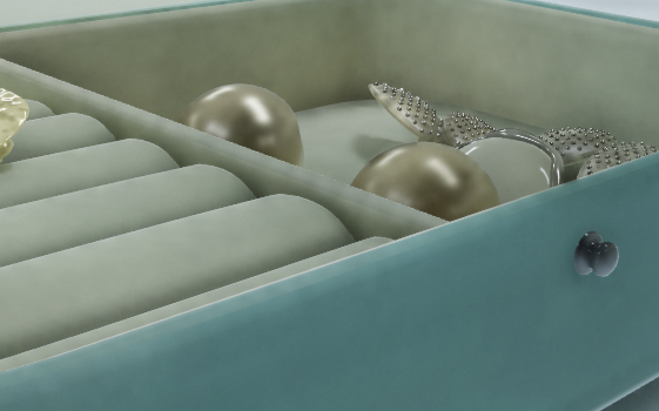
Tell me the distance from the camera to point (229, 334).
Options: 4.2 cm | 8.4 cm | 16.9 cm
8.4 cm
Does point (100, 263) lie farther from the camera than point (253, 197)?
Options: No | Yes
No
From the camera's point of view, is point (426, 99) or point (216, 206) farther away?
Options: point (216, 206) | point (426, 99)
point (426, 99)
How far away does point (66, 217) sit from the point where this was shot?
Options: 23.9 cm | 11.4 cm | 34.7 cm | 16.5 cm
11.4 cm
